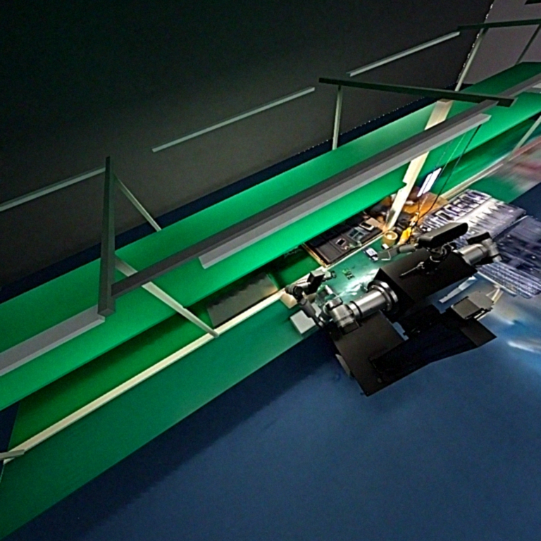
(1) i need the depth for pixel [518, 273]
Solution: About 3.6 ft.
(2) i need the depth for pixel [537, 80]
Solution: About 2.6 ft.
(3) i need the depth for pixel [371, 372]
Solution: About 4.5 ft.
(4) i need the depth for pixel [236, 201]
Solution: About 4.6 ft.
